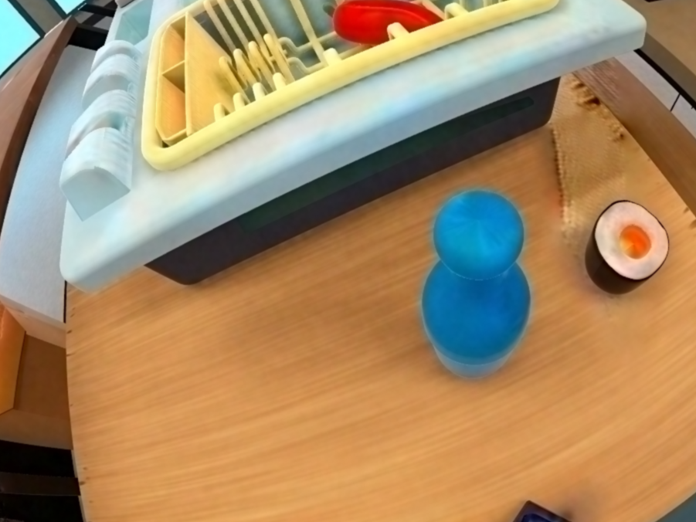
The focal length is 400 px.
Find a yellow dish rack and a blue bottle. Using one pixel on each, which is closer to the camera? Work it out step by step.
Yellow dish rack: pixel (196, 96), depth ~ 15.4 cm
Blue bottle: pixel (485, 313), depth ~ 9.2 cm
Compare the depths: 9.2 < 15.4
Closer to the camera: blue bottle
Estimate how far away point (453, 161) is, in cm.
19.4
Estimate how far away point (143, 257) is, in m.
0.135
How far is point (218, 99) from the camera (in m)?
0.174
